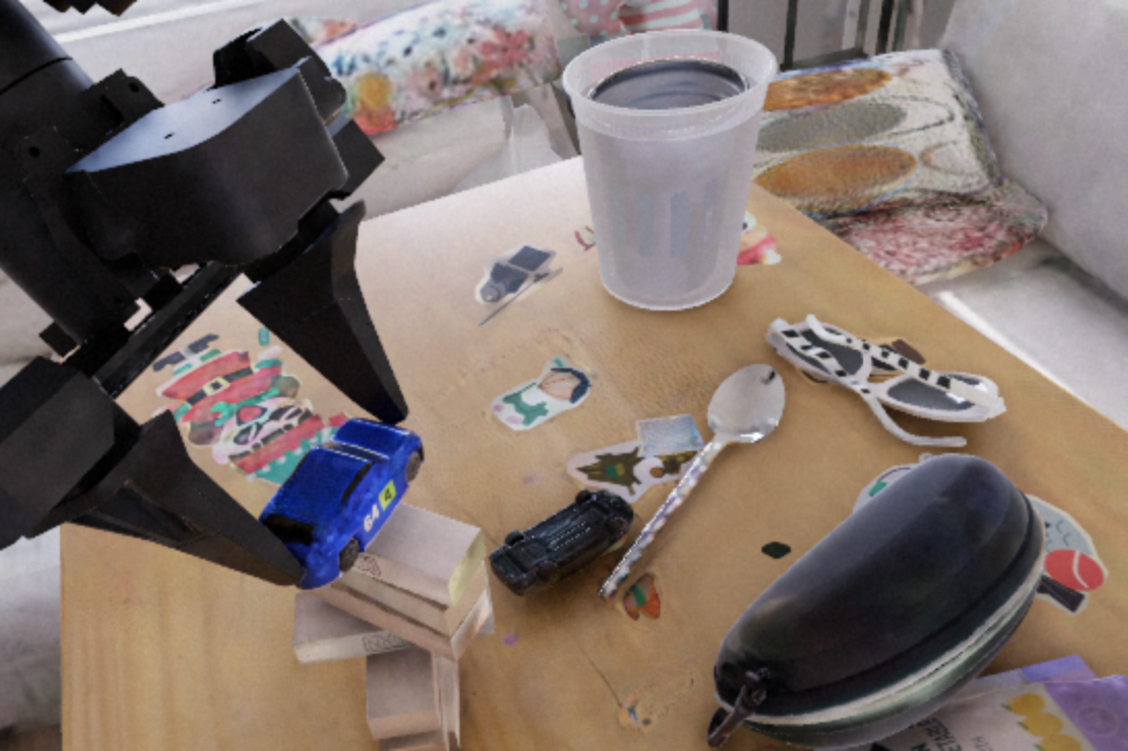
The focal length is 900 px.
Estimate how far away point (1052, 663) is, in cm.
33.6
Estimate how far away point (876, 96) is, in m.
1.469
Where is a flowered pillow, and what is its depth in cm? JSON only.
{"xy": [396, 87], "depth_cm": 160.1}
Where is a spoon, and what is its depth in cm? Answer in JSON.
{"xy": [750, 396], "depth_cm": 47.7}
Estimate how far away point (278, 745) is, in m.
0.366
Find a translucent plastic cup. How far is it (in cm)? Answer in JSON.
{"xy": [657, 203], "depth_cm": 50.3}
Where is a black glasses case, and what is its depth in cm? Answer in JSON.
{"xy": [862, 625], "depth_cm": 30.2}
